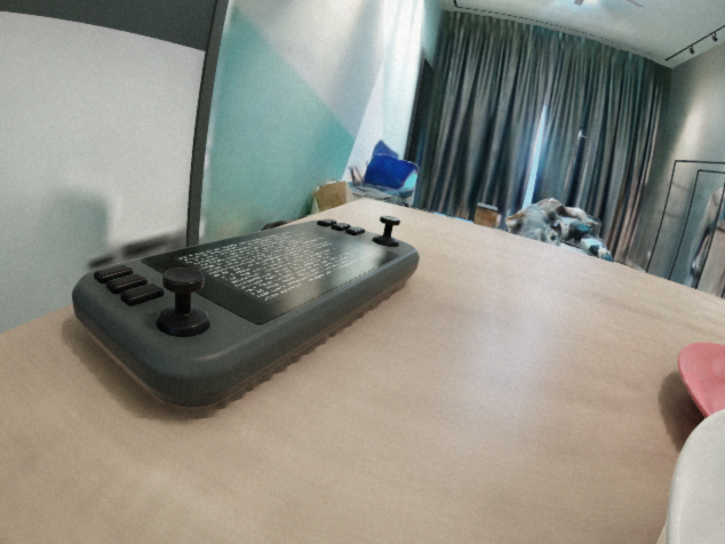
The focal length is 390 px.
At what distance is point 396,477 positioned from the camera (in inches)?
4.44

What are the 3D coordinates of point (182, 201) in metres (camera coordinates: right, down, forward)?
(-0.653, -0.253, 1.279)

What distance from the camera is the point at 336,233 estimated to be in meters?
0.283

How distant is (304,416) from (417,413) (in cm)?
4.5

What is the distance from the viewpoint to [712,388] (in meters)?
0.178

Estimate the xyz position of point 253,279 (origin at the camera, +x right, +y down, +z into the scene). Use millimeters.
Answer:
(-51, 4, 176)

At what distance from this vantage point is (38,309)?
794 mm

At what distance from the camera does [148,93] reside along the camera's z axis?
3.165ft

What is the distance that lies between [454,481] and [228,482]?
0.072m

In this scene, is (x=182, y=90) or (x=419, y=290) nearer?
(x=419, y=290)

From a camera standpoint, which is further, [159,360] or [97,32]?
[97,32]

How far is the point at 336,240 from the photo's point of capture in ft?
0.865

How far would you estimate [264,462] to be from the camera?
10.9cm

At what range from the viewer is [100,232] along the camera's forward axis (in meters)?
0.959

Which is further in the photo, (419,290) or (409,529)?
(419,290)

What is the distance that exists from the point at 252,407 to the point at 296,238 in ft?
0.459

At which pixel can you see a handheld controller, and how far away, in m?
(167, 344), 0.113 m
